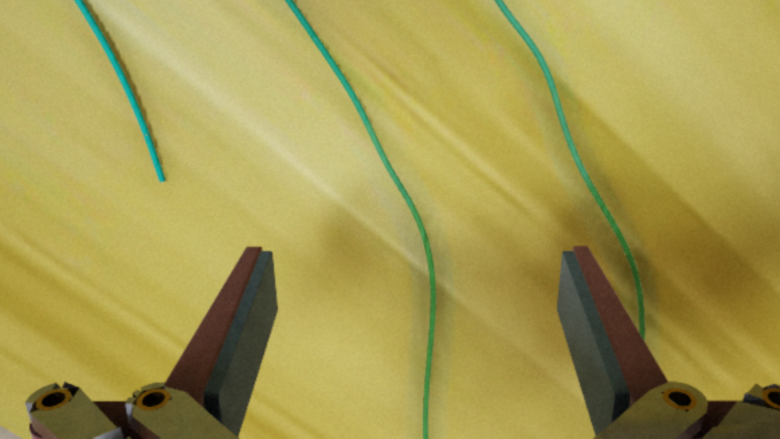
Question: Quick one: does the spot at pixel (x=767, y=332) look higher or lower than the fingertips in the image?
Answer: lower

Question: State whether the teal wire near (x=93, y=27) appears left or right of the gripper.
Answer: left

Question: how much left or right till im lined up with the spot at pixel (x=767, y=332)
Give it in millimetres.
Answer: right 145

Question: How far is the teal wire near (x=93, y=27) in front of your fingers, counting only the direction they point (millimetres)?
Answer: 64

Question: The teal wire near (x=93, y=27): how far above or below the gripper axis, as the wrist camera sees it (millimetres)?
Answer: up 54

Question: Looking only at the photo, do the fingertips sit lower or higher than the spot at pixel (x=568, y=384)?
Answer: higher

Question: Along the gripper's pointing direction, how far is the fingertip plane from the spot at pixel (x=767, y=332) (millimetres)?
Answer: 64

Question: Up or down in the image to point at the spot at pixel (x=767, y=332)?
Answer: down

